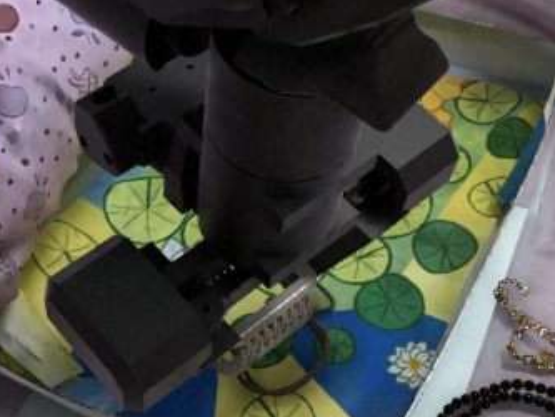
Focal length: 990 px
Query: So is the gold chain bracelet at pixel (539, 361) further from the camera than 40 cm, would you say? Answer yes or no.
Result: yes
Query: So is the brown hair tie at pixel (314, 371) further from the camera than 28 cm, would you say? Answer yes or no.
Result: yes
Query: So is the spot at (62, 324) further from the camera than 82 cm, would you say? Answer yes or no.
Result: no
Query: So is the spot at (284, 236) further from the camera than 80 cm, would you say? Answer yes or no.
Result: no
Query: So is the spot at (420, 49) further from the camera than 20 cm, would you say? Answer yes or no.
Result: yes
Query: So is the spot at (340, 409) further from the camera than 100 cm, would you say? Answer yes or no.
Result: no
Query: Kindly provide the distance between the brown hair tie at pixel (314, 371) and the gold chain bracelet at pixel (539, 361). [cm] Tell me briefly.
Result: roughly 11.9 cm
